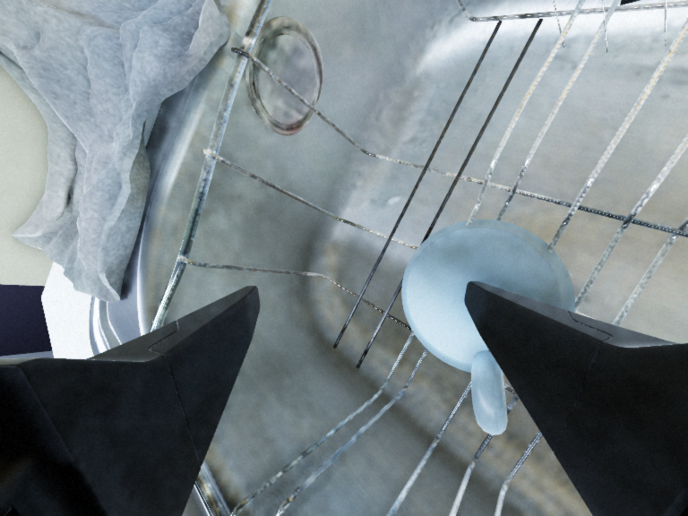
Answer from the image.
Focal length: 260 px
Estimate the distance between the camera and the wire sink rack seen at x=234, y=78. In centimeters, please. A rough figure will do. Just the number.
13

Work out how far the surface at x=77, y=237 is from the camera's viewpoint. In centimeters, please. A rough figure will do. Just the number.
21

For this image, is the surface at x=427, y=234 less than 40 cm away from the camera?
Yes.

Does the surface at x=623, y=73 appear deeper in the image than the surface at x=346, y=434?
Yes.

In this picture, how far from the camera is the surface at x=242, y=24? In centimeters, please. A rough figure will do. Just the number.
15

